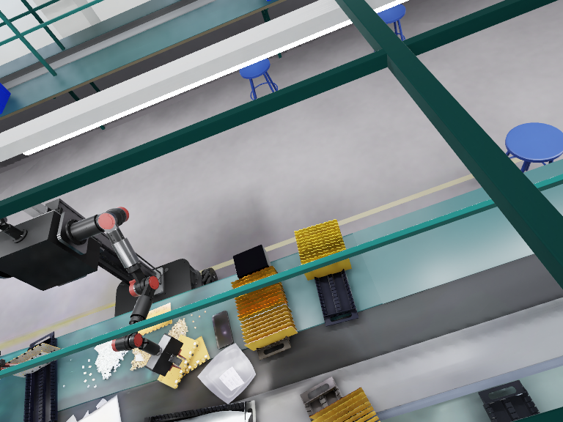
**Question:** Find the real distance, not the image one, between the long black slotted rack at (38, 380) and the translucent plastic bag at (218, 374).
**Answer:** 95 cm

**Question:** distance from camera to the translucent plastic bag at (218, 374)?
**Answer:** 148 cm

**Question:** In terms of depth, which comes first from the camera: the long black slotted rack at (38, 380) or the spot at (533, 317)?
**Answer:** The spot at (533, 317)

**Question:** How far is the spot at (327, 384) beyond the spot at (94, 120) as seen from the camera?
**Answer:** 47 cm

**Question:** I'd like the distance from the camera to the spot at (407, 357).
**Answer:** 134 cm

**Question:** Estimate the true distance between the spot at (407, 357) and the spot at (533, 317).
**Answer:** 47 cm

**Question:** Find the distance between the spot at (401, 329) and the camera.
**Answer:** 141 cm

**Question:** How far off is the spot at (279, 294) from whoever took this picture?
**Answer:** 153 cm

